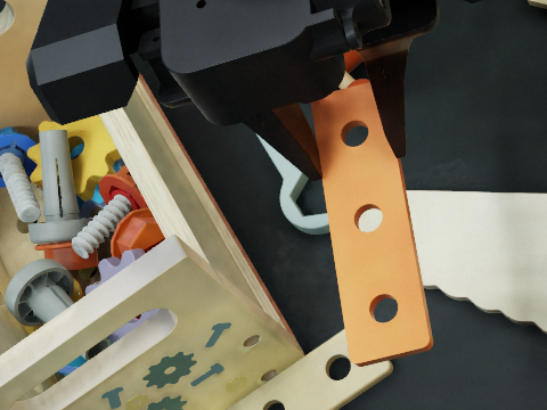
* **depth separation the orange strip seen at (x=361, y=260) to the grey screw seen at (x=46, y=232) (inches):** 5.7
* **distance the grey screw seen at (x=46, y=232) to point (x=105, y=301) (inches):** 5.5
* **depth of the toy screw seen at (x=38, y=306) (inches):** 24.5
* **spatial distance the orange strip seen at (x=361, y=260) to the toy screw seen at (x=38, y=306) (inches):** 7.5
* **point (x=219, y=384) or the blue headed screw seen at (x=5, y=148) farther away:** blue headed screw seen at (x=5, y=148)
* **point (x=398, y=333) distance from viewpoint (inches):** 19.2
